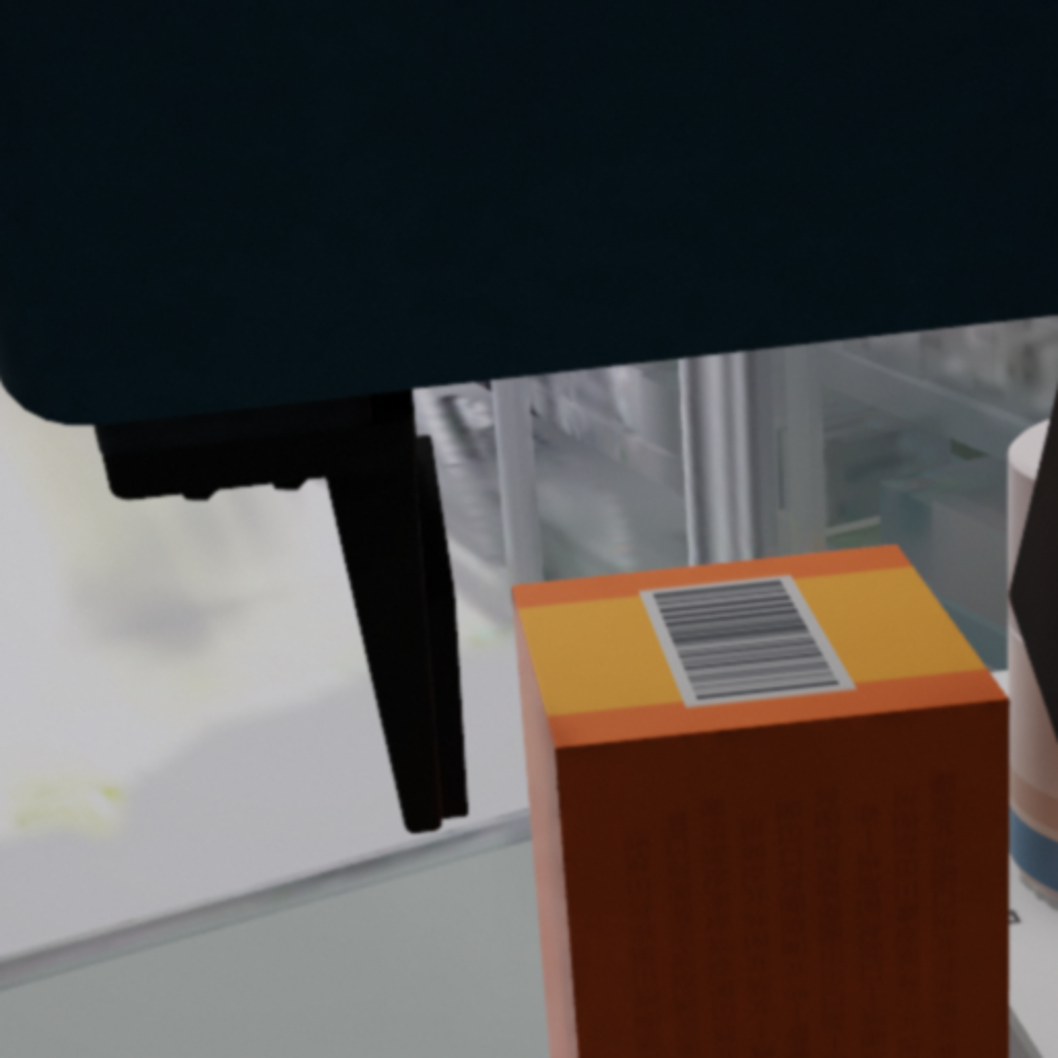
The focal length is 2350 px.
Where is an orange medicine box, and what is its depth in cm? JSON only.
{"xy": [708, 984], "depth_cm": 25.3}
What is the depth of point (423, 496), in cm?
24.1
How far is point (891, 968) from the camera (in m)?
0.254
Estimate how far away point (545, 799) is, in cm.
26.5
